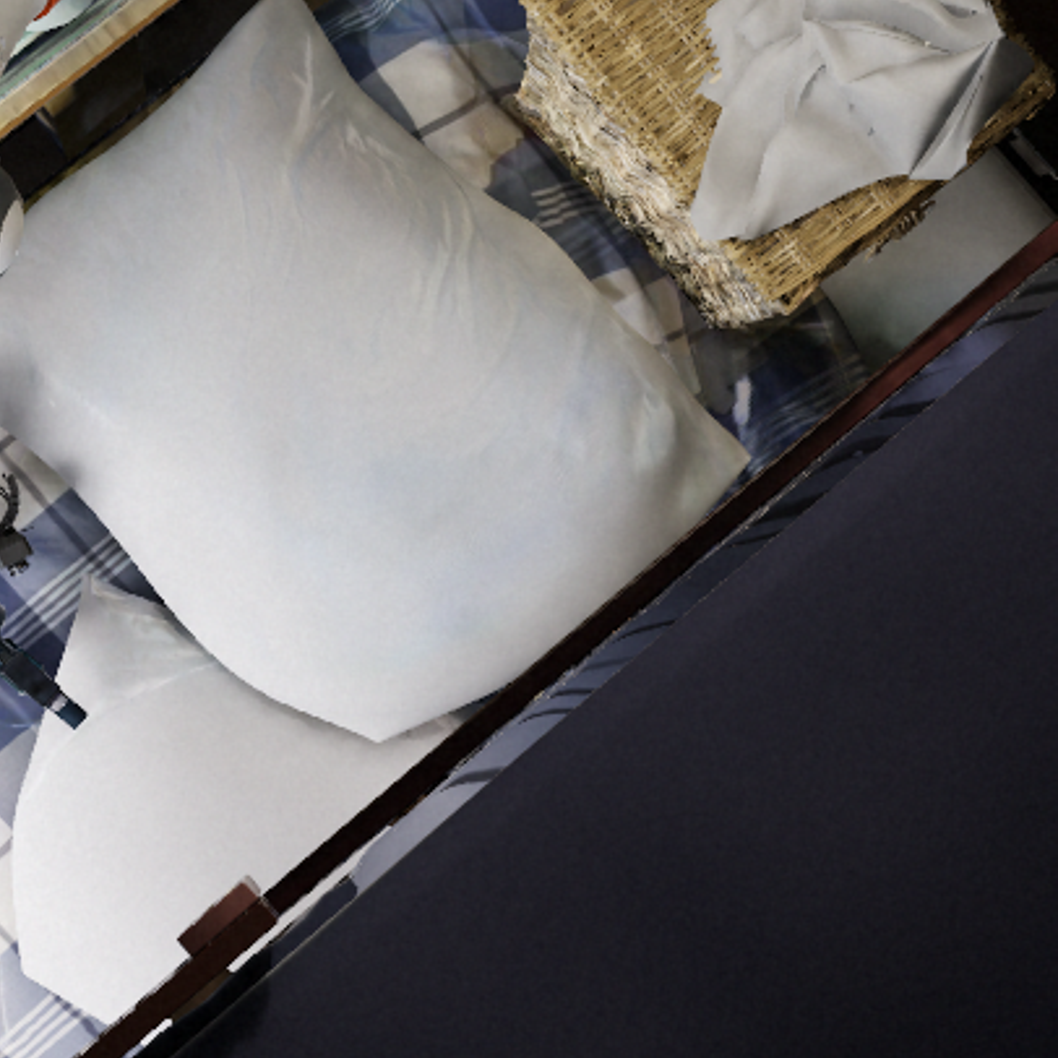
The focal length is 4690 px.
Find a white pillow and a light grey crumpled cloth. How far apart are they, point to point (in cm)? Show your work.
White pillow: pixel (449, 402), depth ≈ 447.1 cm
Light grey crumpled cloth: pixel (837, 74), depth ≈ 406.8 cm
Gap across the image ≈ 41.2 cm
Depth gap = 447.1 - 406.8 = 40.3 cm
Total distance = sqrt(gap across the image^2 + depth gap^2) = sqrt(41.2^2 + 40.3^2) = 57.6 cm
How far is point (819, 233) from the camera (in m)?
4.14
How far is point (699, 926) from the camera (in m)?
3.67
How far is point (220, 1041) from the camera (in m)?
3.61
